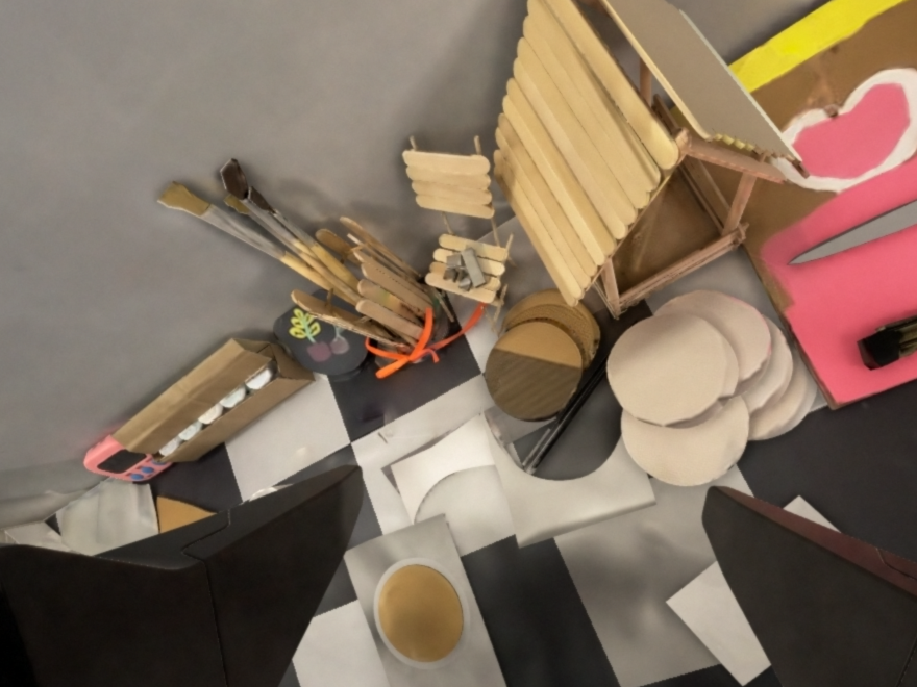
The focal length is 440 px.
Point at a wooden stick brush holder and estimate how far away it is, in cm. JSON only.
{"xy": [429, 322], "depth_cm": 35.8}
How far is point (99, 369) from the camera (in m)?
0.344
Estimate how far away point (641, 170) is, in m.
0.182
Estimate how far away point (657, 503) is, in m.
0.316
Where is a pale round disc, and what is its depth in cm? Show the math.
Pixel: (742, 337)
Edge pixels: (686, 293), (762, 375)
Size in pixels = √((762 − 686)² + (375 − 293)²) = 112 px
Real size ≈ 7.2 cm
Depth = focal length × real size / size in pixels = 440 × 7.2 / 112 = 28.3 cm
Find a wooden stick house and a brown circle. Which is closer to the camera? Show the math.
Wooden stick house: at (590, 229), depth ≈ 22.4 cm
Brown circle: at (540, 301), depth ≈ 34.0 cm
Compare the depths: 22.4 < 34.0
Closer to the camera: wooden stick house
